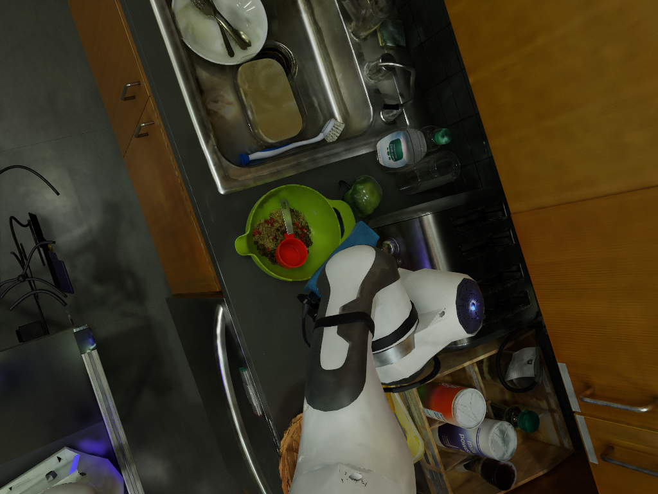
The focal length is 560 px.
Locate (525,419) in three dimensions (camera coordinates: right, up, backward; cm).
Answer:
(39.9, -35.1, -114.1)

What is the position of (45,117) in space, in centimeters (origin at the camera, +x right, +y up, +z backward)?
(-88.7, 40.6, -175.8)

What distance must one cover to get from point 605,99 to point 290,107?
2.562 ft

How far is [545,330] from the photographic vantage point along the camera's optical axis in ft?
3.825

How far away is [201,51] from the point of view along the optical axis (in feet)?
3.983

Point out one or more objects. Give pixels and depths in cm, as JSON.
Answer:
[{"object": "red measuring cup", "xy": [290, 248], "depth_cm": 113.0}, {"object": "green bowl", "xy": [320, 249], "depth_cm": 113.9}, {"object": "dishwasher door", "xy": [205, 358], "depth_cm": 148.7}, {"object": "cabinet door", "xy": [166, 200], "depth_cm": 140.2}]

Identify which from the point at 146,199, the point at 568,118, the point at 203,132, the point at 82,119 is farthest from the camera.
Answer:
the point at 82,119

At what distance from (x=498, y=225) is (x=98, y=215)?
127.5cm

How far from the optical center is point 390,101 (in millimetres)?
1288

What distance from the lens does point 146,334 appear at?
72.05 inches

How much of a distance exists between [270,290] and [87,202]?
3.143ft

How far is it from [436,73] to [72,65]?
121.1cm

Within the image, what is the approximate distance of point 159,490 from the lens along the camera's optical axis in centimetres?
180.6

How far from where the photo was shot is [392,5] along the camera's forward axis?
1.149 metres

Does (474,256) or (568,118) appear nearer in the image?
(568,118)

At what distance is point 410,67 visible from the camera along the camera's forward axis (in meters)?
1.035

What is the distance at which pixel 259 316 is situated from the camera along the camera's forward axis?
1.111m

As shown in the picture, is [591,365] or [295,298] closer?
[591,365]
